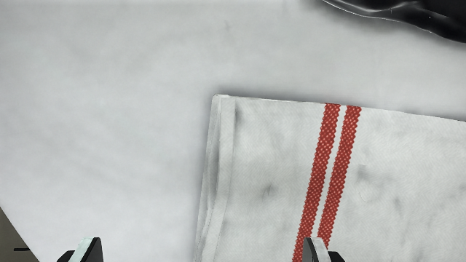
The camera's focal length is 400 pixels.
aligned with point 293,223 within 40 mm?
no
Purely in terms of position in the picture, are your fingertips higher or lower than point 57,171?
lower
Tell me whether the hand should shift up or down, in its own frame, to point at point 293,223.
down
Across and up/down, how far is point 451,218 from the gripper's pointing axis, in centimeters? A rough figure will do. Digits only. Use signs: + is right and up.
[15, -3]
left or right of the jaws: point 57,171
left
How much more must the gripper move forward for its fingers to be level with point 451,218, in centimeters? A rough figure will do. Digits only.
7
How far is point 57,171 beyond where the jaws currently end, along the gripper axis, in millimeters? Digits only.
77
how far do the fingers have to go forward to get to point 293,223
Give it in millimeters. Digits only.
69
